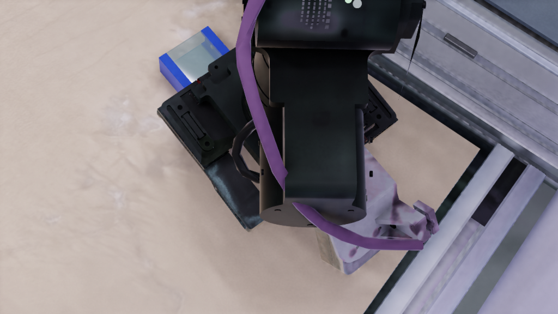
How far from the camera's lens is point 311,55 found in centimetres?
48.1

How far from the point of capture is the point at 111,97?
707 mm

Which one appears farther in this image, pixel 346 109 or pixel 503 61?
pixel 503 61

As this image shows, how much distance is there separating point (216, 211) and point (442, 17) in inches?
9.60

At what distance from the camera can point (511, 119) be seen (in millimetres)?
729

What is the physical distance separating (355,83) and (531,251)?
20.3 centimetres

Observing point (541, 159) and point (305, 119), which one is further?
point (541, 159)

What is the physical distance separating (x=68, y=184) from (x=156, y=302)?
10.9 cm

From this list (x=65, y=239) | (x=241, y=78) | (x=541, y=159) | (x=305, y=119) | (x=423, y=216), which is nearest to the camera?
(x=241, y=78)

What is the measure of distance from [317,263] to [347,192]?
0.694 feet

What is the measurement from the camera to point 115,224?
2.188 feet

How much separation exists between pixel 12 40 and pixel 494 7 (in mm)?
407

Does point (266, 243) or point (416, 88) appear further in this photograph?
point (416, 88)

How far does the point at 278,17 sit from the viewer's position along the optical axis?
43.5 cm

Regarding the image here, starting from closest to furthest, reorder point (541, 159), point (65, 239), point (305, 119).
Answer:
point (305, 119)
point (65, 239)
point (541, 159)

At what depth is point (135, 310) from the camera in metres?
0.643

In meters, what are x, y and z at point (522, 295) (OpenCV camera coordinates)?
(0.126, 0.072, 0.488)

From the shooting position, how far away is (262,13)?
434 mm

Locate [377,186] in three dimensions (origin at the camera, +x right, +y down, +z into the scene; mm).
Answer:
(62, 18, 586)

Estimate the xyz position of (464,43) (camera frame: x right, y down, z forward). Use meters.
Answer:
(0.146, -0.090, 0.742)

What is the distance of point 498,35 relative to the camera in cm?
75.2

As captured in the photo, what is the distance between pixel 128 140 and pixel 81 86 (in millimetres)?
58

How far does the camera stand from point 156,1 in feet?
2.438
